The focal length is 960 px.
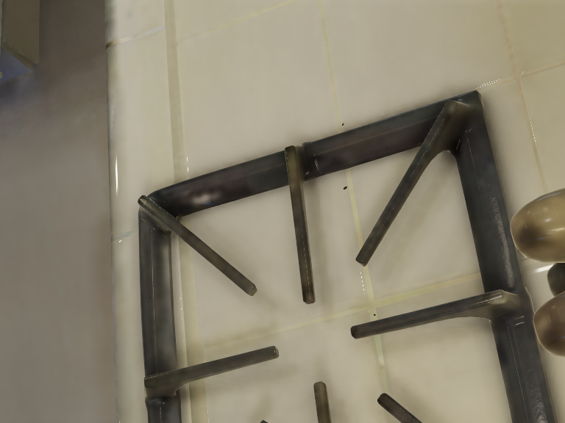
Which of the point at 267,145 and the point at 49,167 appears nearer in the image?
the point at 267,145

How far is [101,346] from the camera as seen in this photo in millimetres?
1725

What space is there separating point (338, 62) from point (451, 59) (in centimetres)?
7.4

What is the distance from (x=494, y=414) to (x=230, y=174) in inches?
8.61

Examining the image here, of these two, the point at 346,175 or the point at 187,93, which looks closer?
the point at 346,175

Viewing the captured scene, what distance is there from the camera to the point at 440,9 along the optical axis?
0.59 metres

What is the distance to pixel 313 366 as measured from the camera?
53.8cm

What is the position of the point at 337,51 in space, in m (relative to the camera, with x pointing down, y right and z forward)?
(-0.103, 0.035, 0.610)

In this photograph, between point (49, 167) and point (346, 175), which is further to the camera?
point (49, 167)

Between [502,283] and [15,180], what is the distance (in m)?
1.61

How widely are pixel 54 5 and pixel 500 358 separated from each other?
1807mm

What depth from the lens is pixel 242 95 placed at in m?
0.63

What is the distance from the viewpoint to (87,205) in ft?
6.10

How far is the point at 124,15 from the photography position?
698mm

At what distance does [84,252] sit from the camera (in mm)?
1819

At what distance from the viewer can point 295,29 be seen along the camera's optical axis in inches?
24.82

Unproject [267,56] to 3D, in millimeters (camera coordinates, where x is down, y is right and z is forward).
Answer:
(-103, -10, 632)

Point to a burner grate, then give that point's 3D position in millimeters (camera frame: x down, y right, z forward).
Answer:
(521, 363), at (76, 120, 480)
